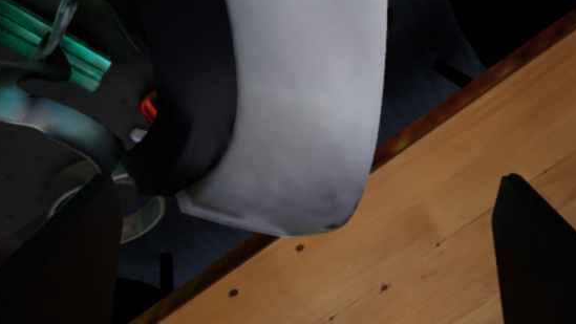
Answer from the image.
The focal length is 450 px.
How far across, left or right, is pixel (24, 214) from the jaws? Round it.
It's 0.22 metres left.
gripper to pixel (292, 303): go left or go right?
From what I can see, left.
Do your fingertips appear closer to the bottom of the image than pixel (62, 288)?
No.
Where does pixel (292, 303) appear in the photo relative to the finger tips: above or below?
In the photo, pixel (292, 303) is below the finger tips.
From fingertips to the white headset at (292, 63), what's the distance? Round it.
roughly 0.05 metres
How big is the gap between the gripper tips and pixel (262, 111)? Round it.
It measures 0.06 metres.
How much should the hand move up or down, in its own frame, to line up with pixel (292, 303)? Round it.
0.34 metres down in the tool frame.
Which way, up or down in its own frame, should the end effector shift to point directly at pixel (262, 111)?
The gripper should go down.
